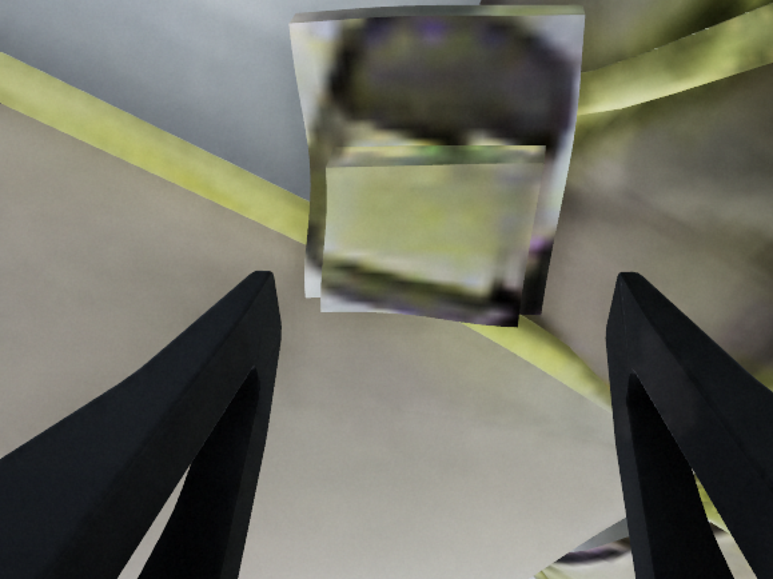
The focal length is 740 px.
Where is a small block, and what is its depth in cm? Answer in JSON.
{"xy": [475, 90], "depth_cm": 11.2}
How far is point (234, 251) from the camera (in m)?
0.14
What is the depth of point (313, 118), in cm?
11.8
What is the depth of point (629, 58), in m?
0.11
